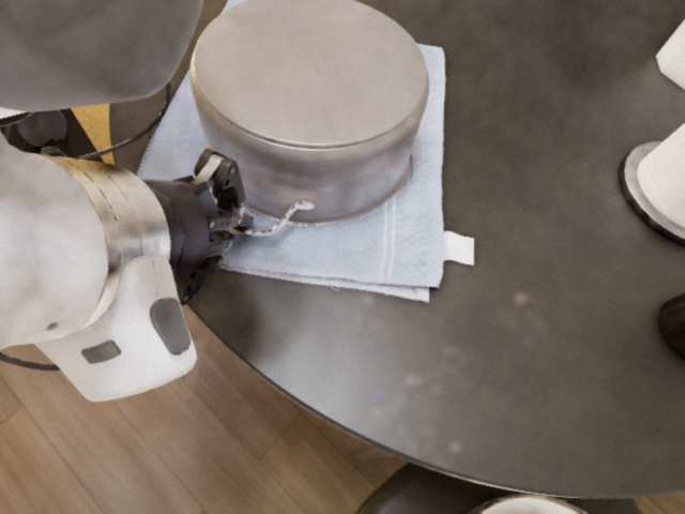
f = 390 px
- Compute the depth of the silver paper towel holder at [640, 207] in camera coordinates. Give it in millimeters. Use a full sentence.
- From the lens, the silver paper towel holder at [640, 207] is about 469mm away.
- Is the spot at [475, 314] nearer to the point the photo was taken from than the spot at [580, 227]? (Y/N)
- Y
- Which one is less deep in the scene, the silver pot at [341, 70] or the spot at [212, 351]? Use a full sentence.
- Comparing how far the silver pot at [341, 70] and the spot at [212, 351] are from the camera, the nearer is the silver pot at [341, 70].
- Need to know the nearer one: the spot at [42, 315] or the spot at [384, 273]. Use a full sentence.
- Of the two, the spot at [42, 315] and the spot at [384, 273], the one nearest the camera is the spot at [42, 315].
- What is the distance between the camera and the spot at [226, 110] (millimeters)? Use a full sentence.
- The camera sees the spot at [226, 110] at a depth of 338mm.
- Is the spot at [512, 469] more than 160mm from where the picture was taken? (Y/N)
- Y
